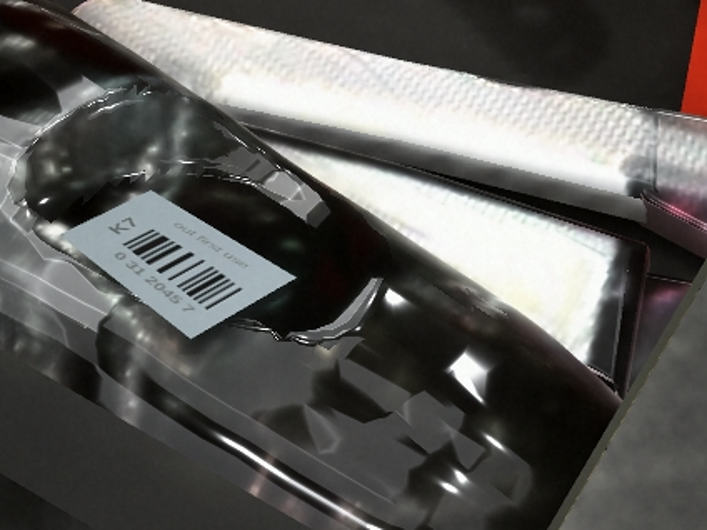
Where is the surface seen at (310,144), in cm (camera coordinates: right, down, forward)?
(-0.7, -1.9, 32.8)

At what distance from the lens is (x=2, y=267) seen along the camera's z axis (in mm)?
292

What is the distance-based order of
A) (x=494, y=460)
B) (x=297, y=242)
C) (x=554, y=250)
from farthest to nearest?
1. (x=554, y=250)
2. (x=297, y=242)
3. (x=494, y=460)

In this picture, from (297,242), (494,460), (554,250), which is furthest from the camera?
(554,250)

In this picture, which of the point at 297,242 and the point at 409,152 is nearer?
the point at 297,242

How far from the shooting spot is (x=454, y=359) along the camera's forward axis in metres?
0.280

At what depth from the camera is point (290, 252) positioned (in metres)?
0.294

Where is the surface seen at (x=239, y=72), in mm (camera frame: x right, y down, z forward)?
(-18, -31, 333)

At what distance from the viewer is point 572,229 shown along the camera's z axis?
32.1 cm

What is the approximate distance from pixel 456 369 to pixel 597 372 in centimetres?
4.0

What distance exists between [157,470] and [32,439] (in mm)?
16

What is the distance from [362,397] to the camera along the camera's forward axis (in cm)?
27.8

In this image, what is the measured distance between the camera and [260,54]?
0.334 meters

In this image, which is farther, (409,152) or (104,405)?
(409,152)

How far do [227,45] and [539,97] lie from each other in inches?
1.98

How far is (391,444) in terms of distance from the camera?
275 mm

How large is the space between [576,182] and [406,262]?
1.91 inches

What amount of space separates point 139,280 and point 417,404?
0.042m

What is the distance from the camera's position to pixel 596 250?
32.0 centimetres

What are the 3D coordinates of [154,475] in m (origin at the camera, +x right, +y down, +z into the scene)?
(-0.024, 0.025, 0.248)

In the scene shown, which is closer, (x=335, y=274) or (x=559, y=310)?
(x=335, y=274)

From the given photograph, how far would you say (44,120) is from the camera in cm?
30.3
